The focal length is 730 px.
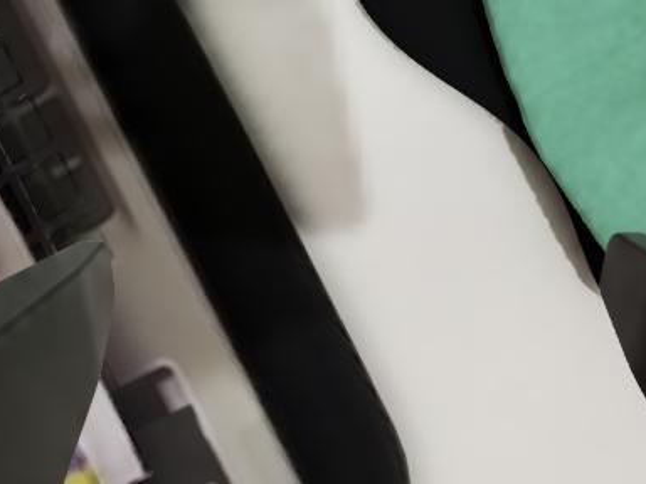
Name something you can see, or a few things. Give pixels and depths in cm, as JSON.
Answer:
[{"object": "black slab", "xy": [256, 246], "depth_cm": 21.0}]

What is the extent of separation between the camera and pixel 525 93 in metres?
0.193

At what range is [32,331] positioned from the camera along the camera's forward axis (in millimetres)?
81

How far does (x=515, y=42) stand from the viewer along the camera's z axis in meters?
0.192

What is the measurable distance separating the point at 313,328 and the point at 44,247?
0.262 feet

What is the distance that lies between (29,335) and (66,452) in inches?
0.79

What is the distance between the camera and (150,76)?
21.0 centimetres

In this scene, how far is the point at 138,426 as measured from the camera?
203 millimetres

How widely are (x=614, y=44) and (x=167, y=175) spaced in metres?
0.125

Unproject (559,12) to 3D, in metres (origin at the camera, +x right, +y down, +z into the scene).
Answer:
(0.060, -0.059, 0.189)

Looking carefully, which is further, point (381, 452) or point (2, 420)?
point (381, 452)

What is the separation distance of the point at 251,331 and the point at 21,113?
0.295 ft

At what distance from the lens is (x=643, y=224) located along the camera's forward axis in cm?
18.4

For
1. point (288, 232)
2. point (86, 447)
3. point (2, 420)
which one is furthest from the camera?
point (288, 232)

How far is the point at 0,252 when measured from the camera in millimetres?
184

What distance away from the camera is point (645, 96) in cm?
18.4

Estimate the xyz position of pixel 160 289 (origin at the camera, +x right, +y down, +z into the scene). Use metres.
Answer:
(-0.045, 0.013, 0.198)

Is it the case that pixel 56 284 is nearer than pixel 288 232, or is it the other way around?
pixel 56 284
